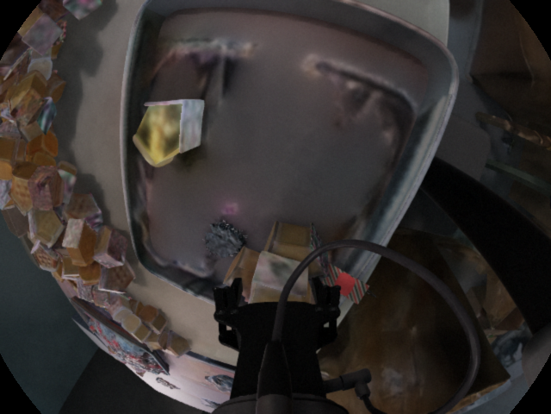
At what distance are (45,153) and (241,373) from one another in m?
0.468

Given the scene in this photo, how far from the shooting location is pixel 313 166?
0.225 meters

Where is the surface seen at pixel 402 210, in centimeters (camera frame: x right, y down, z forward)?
(12.7, 0.3, 19.0)

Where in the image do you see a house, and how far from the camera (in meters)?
(167, 122), 0.185 meters

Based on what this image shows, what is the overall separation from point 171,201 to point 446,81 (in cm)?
35.7

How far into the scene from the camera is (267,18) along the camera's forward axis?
0.521ft

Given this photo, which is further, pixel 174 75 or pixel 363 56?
pixel 174 75

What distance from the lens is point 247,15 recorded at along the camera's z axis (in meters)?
0.159

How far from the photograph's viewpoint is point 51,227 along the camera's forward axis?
0.230 m

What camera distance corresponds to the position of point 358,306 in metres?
0.609

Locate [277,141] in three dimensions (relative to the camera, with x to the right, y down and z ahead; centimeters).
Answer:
(0.2, -6.9, 21.9)

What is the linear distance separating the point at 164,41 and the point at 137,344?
816mm

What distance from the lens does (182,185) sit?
0.865 feet

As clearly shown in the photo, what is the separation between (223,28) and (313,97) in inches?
4.94

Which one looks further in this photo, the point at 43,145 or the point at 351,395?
the point at 351,395

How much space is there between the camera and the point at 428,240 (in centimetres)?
98.3

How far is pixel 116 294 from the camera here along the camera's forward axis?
16.21 inches

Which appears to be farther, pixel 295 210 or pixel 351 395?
pixel 351 395
